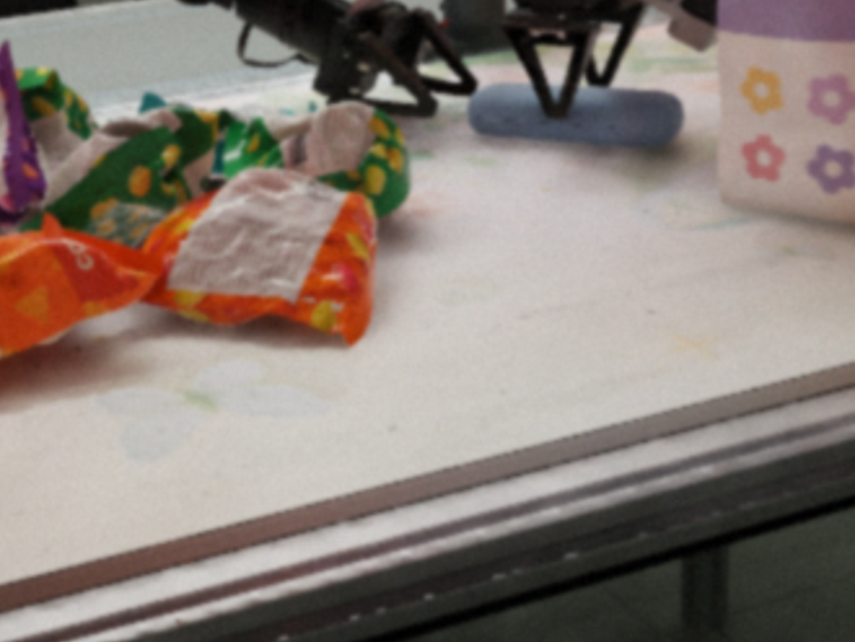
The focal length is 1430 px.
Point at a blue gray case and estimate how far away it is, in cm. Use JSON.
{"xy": [643, 125], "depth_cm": 103.0}
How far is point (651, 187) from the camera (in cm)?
96.2
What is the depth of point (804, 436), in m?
0.654
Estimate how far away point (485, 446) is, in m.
0.638
